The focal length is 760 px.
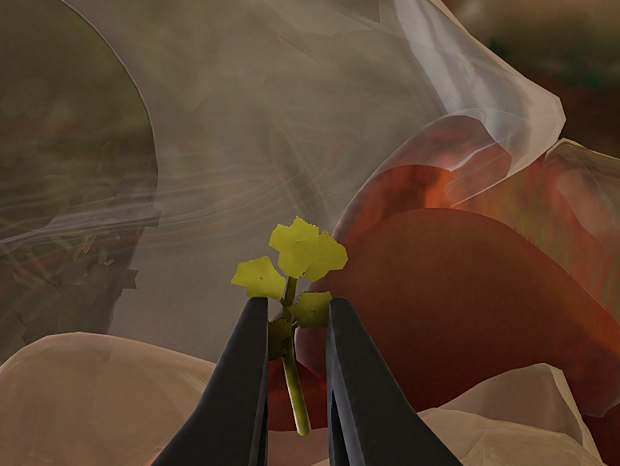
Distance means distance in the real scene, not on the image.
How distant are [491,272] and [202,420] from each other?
5.00 inches

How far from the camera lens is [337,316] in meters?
0.118

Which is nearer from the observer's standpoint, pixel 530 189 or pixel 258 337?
pixel 258 337

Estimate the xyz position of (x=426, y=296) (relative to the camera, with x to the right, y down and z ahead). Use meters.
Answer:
(0.030, 0.017, 0.197)

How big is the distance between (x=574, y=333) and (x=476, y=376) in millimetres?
30

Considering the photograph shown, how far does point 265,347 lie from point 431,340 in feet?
0.322

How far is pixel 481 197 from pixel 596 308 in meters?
0.045

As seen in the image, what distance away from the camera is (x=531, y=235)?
21.1 cm

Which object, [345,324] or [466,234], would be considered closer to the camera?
[345,324]

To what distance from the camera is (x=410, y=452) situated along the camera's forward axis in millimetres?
86

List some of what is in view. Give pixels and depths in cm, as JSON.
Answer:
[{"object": "yellow leafy sprig", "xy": [307, 254], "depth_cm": 12.0}]

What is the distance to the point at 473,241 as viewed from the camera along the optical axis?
7.96 inches

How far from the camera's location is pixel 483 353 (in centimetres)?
20.3

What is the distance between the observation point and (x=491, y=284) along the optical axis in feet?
0.660

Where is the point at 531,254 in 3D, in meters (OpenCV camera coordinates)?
(0.060, 0.006, 0.208)

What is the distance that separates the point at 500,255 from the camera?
204mm

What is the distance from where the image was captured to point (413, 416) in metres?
0.093

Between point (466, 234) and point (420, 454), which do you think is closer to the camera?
point (420, 454)
